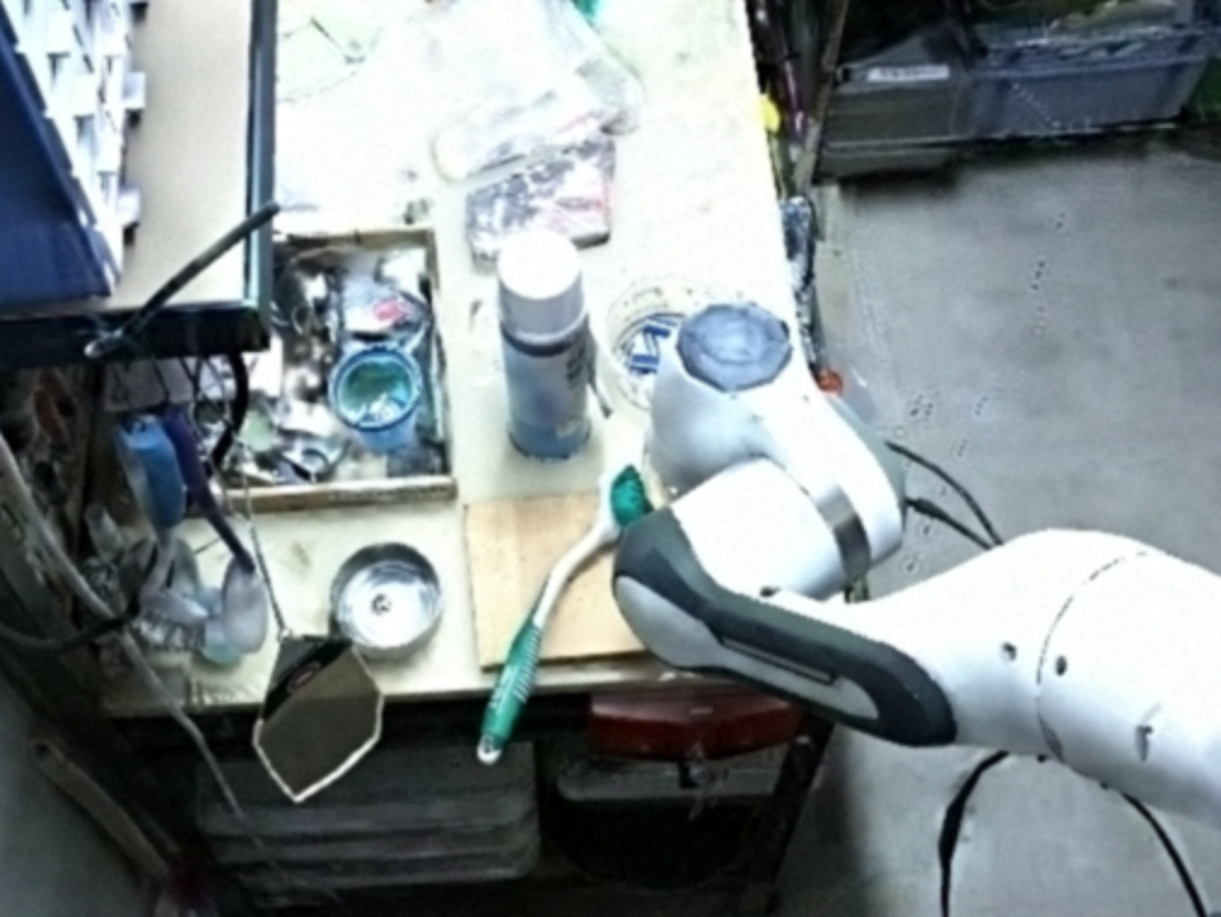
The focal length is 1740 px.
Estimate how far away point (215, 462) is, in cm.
105.0
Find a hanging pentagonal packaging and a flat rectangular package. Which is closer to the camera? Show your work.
Hanging pentagonal packaging: pixel (307, 722), depth ≈ 130.7 cm
Flat rectangular package: pixel (493, 208), depth ≈ 154.9 cm
Compare the depths: 130.7 < 154.9
Closer to the camera: hanging pentagonal packaging
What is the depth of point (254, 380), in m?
1.440
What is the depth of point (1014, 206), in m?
2.625
